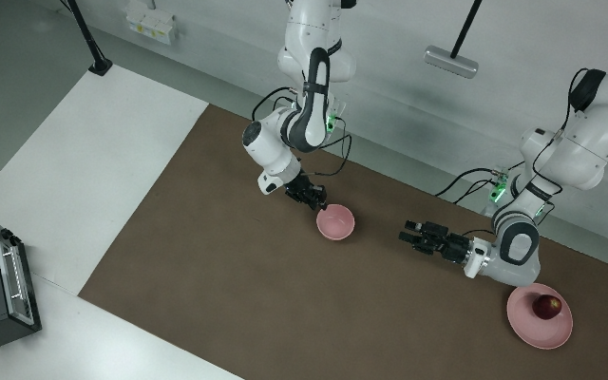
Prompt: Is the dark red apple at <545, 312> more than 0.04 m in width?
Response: yes

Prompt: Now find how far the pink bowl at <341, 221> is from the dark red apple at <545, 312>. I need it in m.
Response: distance from the dark red apple at <545, 312> to the pink bowl at <341, 221> is roughly 0.66 m

